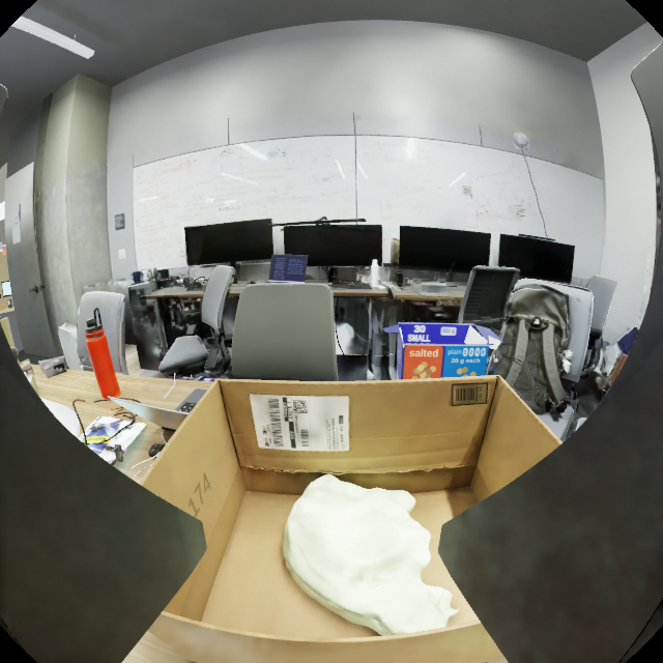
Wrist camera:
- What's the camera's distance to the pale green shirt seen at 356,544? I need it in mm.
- 352 millimeters.
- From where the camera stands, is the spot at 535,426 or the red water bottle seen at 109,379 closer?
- The spot at 535,426.
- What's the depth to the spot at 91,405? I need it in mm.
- 800 millimeters.
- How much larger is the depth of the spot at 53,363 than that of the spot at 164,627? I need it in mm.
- 868 millimeters.
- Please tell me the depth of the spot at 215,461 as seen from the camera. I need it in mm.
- 407 millimeters.
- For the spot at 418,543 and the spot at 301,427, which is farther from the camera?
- The spot at 301,427.
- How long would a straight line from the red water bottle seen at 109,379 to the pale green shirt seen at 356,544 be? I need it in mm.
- 928 millimeters.
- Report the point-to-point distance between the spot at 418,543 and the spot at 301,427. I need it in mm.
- 254 millimeters.
